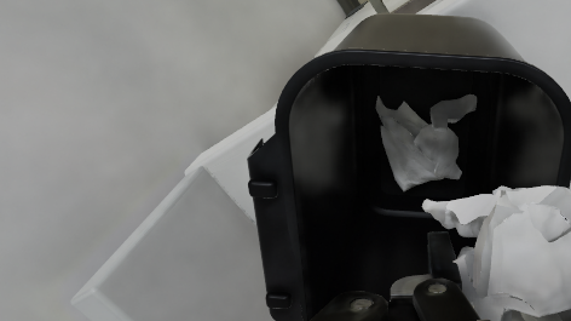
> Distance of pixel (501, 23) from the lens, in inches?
13.0 in
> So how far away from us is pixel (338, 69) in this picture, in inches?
12.5 in
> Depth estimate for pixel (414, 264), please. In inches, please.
14.1 in
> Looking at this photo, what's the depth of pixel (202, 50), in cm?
57.6 cm
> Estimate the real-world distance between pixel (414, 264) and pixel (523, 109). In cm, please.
14.5 cm
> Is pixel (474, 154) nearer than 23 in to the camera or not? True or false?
true
